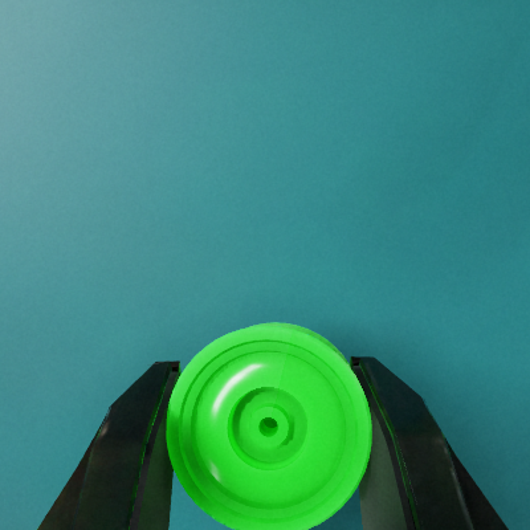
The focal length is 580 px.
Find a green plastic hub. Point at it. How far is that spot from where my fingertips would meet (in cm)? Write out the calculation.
Where the fingertips would meet: pixel (271, 365), depth ≈ 11.5 cm
Green plastic hub: pixel (256, 468), depth ≈ 9.6 cm
Ahead = object depth - fingertip depth = 9.6 - 11.5 = -1.9 cm
Right of the fingertips ≈ -0.3 cm
Down from the fingertips ≈ 1.4 cm
Straight-line distance = √(ahead² + right² + down²) = √((-1.9)² + (-0.3)² + 1.4²) = 2.4 cm
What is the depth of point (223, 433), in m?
0.097
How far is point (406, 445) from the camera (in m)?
0.082
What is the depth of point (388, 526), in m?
0.082
